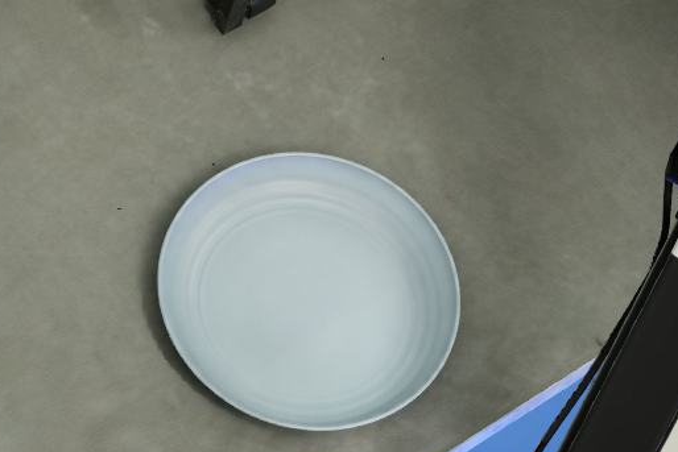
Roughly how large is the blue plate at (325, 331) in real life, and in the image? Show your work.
Real size ≈ 19.5 cm
Opposite edges: (171, 223), (445, 359)
Size in pixels = √((445 − 171)² + (359 − 223)²) = 306 px
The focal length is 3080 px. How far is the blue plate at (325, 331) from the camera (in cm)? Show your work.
Depth = focal length × real size / size in pixels = 3080 × 19.5 / 306 = 196.3 cm
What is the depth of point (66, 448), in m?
1.909
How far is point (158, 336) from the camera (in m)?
1.953
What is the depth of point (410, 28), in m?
2.086
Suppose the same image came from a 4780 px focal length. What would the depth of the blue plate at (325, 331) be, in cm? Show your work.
Depth = focal length × real size / size in pixels = 4780 × 19.5 / 306 = 304.6 cm
